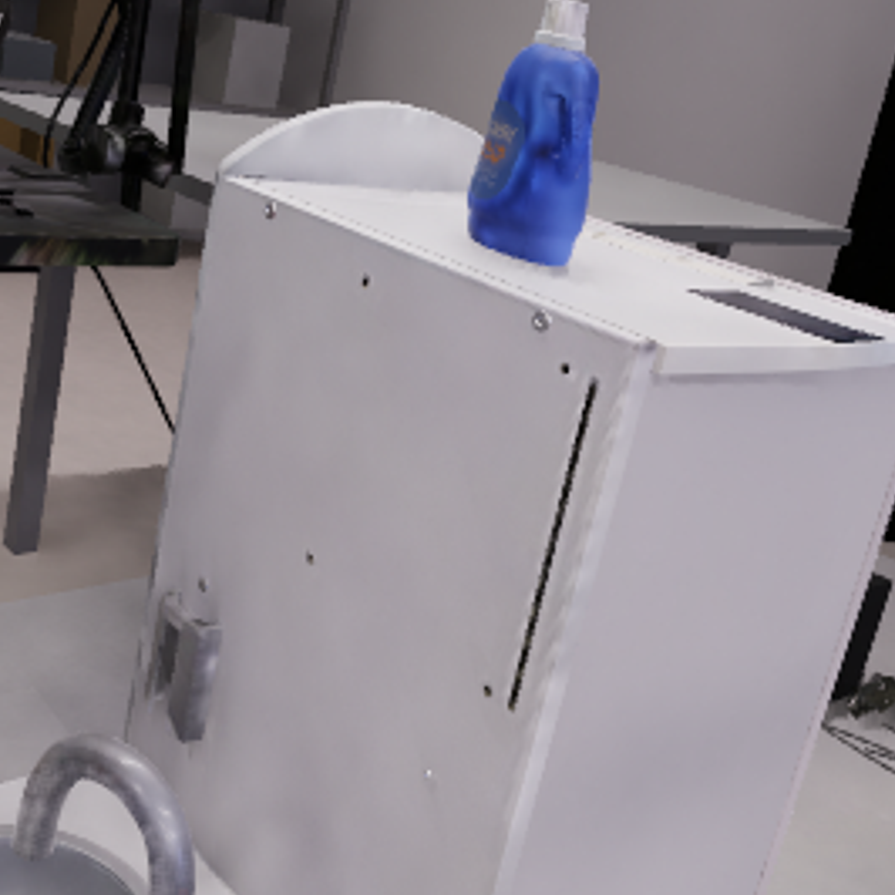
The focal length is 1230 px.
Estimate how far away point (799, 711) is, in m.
0.667
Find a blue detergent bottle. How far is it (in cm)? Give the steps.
Pixel: (540, 163)
Opposite edges: (514, 258), (561, 47)
Span in pixels = sqrt((561 - 514)**2 + (258 - 47)**2) = 216 px
Real span ~ 10.4 cm
Depth = focal length * real span / span in pixels = 1230 * 10.4 / 216 = 59.2 cm
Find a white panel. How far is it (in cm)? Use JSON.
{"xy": [422, 159], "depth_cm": 78.1}
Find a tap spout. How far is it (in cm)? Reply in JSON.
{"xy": [122, 782], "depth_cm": 51.3}
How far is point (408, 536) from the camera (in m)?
0.575
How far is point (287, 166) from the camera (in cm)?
71.6
